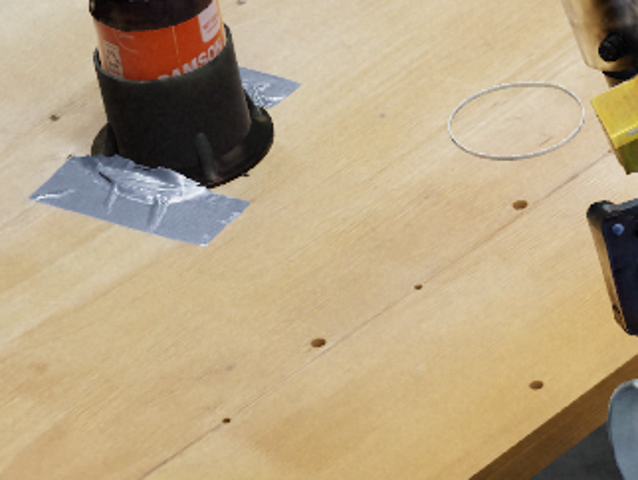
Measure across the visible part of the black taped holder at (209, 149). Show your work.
Actual size ≈ 9.3 cm
Opposite edges: (101, 128), (253, 100)
Apparent size = √((253 - 101)² + (128 - 100)²) = 155 px
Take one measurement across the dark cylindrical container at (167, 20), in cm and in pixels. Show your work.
Actual size ≈ 7.2 cm
Opposite edges: (95, 34), (220, 11)
Apparent size = √((220 - 95)² + (34 - 11)²) = 127 px
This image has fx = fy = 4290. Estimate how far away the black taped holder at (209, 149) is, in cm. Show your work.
Depth = focal length × actual size / apparent size = 4290 × 9.3 / 155 = 257.4 cm
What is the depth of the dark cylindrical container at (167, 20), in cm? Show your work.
Depth = focal length × actual size / apparent size = 4290 × 7.2 / 127 = 243.2 cm
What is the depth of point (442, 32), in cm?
256.3
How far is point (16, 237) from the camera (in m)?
2.424
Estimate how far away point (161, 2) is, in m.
2.394
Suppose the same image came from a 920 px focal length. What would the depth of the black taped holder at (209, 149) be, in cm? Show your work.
Depth = focal length × actual size / apparent size = 920 × 9.3 / 155 = 55.2 cm
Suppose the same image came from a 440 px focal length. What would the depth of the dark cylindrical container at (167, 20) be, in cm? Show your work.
Depth = focal length × actual size / apparent size = 440 × 7.2 / 127 = 24.9 cm
